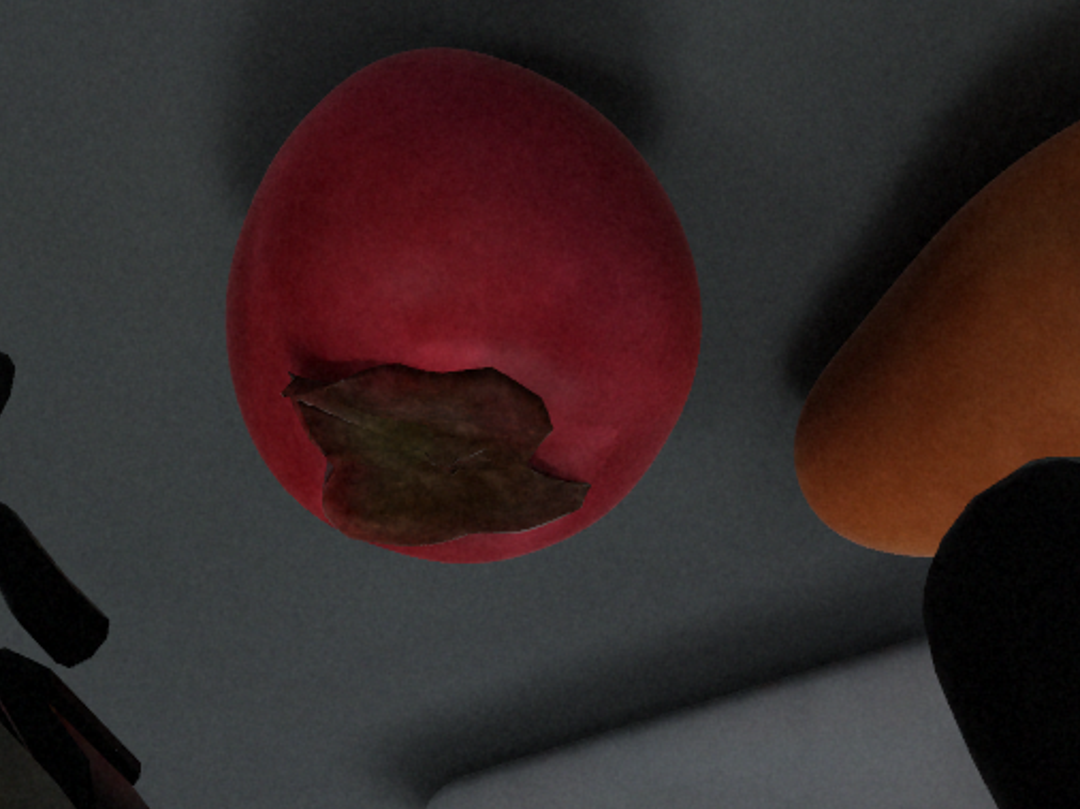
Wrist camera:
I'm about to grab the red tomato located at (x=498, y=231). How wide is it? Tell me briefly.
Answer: 7.4 cm or so.
